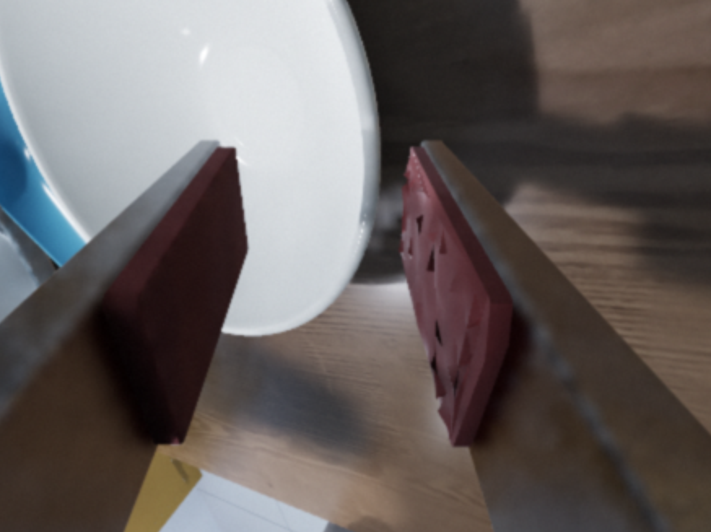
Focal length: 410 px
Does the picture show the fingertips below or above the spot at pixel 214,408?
In the picture, the fingertips are above the spot at pixel 214,408.

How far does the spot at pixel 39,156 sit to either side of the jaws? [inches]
That's 4.4 in to the left.

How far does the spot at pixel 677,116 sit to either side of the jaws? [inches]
That's 3.7 in to the right.

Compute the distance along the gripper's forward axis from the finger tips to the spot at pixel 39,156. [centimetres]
Around 8.2 cm to go.

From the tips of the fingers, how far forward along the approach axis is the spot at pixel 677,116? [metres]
About 0.044 m.

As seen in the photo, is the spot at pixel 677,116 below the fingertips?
No.

